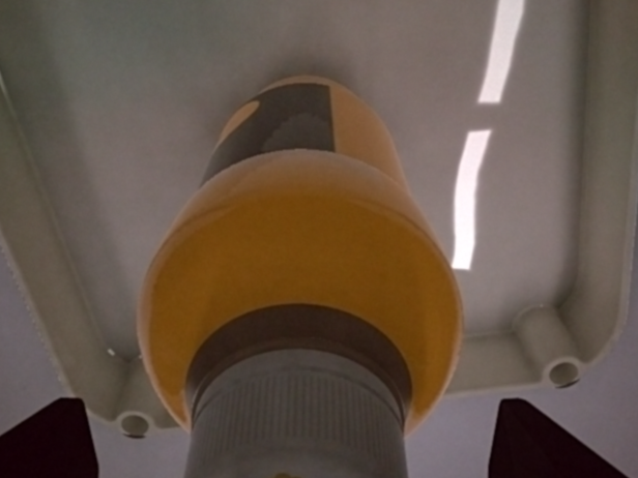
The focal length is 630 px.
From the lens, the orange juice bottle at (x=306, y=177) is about 11 centimetres away.
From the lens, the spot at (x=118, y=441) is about 29 centimetres away.
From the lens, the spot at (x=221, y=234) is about 10 centimetres away.
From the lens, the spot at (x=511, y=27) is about 20 centimetres away.
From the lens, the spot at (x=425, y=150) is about 22 centimetres away.
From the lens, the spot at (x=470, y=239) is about 24 centimetres away.
